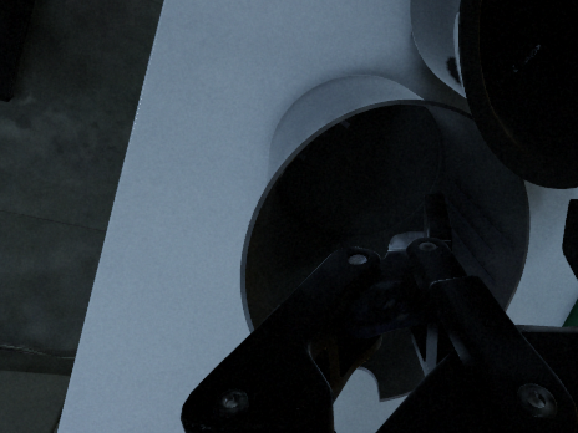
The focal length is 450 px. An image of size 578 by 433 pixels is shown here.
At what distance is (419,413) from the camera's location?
0.073 metres

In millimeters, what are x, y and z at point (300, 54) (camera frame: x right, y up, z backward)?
(15, 121, -341)

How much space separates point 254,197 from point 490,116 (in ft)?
0.770

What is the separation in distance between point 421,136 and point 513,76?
3.67 inches

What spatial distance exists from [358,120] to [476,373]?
0.998ft

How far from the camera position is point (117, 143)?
1.264 meters

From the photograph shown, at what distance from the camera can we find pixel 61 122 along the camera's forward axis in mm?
1240

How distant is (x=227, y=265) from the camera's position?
0.423 metres

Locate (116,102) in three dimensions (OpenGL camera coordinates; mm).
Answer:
(-358, 274, -1217)

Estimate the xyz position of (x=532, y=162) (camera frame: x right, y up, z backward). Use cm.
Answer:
(12.6, 2.8, -20.5)

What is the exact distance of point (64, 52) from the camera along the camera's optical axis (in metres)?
1.168

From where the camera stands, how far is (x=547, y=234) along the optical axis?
1.378 ft

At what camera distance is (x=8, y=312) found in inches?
58.16

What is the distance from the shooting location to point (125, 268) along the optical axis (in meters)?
0.421

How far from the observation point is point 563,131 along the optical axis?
0.247 m
